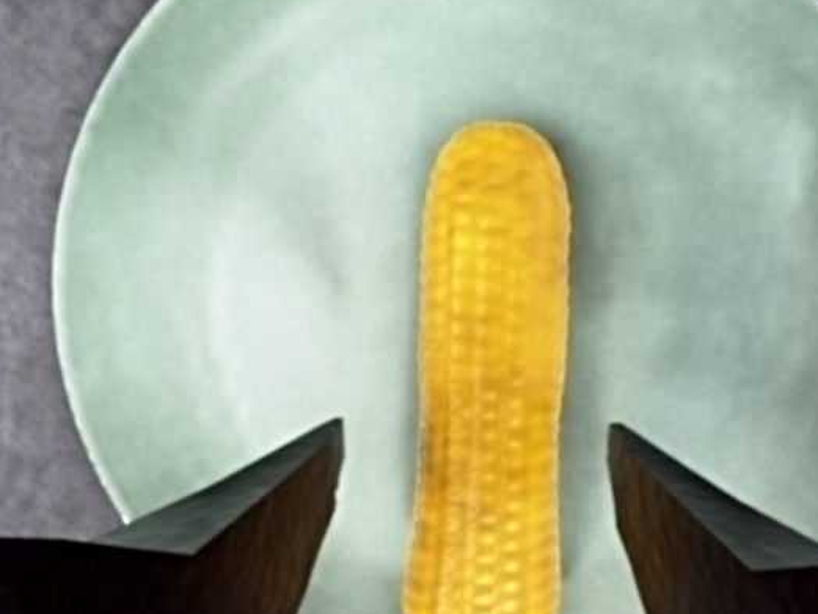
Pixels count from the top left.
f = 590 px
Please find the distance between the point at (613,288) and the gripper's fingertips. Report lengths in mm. Close to 55 millimetres.
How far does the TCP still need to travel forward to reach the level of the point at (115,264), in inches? 0.9 inches.
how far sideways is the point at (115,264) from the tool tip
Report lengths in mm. About 90 millimetres left.
